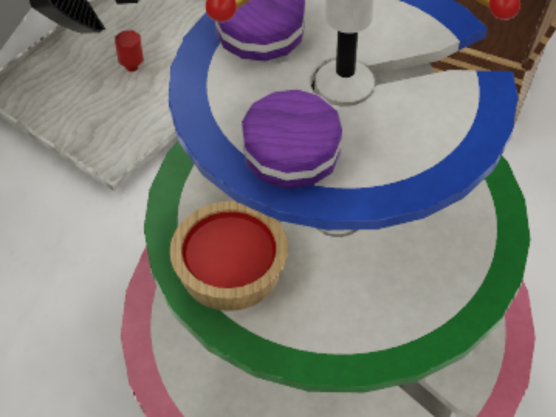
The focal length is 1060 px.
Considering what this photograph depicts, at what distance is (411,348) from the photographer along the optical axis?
1.490 feet

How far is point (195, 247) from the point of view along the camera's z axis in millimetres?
470

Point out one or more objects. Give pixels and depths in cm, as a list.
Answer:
- tart [240, 264]: 46.5 cm
- macaron [295, 135]: 38.2 cm

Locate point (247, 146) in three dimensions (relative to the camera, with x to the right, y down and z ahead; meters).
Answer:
(-0.011, -0.023, 0.386)

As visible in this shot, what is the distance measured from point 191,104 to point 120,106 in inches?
13.45

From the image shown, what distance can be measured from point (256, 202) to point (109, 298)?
29.1 cm

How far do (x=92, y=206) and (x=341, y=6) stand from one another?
1.168 ft

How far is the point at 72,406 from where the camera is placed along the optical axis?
61.4cm

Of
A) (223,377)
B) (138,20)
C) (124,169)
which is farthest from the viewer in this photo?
(138,20)

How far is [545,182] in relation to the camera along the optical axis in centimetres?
71.1

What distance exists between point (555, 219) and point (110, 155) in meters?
0.301

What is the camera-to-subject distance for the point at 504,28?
31.24 inches

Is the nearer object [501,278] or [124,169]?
[501,278]

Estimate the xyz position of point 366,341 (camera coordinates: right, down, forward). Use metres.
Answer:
(0.038, 0.057, 0.456)

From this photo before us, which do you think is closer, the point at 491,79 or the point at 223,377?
the point at 491,79

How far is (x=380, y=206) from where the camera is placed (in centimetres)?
38.7

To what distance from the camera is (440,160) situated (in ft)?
1.314

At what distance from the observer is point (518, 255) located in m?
0.483
